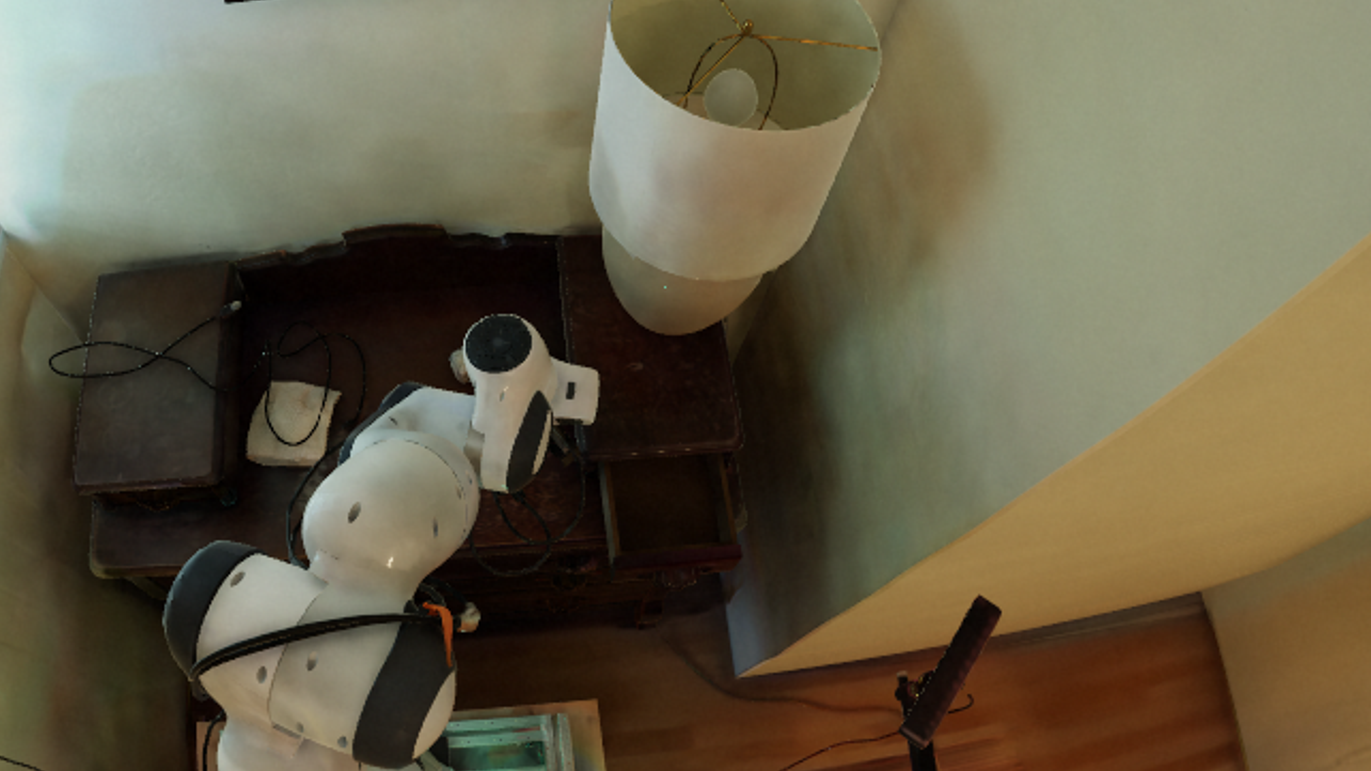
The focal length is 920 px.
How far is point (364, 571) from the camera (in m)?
0.604
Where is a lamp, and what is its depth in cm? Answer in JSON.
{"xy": [660, 171], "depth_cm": 91.1}
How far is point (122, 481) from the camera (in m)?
1.173
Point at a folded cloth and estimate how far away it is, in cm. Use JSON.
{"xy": [302, 398], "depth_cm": 137.6}
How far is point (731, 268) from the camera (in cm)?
104.6
